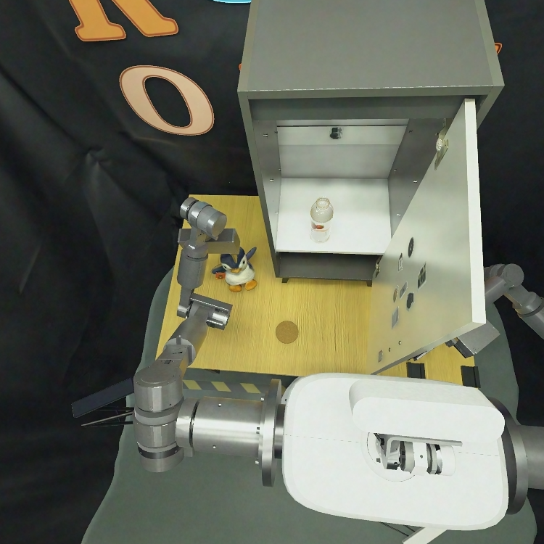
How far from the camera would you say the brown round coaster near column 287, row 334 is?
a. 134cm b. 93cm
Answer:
a.
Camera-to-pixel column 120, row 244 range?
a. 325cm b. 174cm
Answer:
b.
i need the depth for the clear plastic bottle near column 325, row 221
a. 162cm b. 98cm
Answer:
b.
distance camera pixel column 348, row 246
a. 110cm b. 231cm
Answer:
a.
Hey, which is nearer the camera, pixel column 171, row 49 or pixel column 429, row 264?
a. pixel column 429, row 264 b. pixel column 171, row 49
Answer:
a.
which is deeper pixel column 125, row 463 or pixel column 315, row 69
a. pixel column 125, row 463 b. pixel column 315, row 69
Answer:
a.
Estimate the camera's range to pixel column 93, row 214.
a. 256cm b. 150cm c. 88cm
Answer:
b.
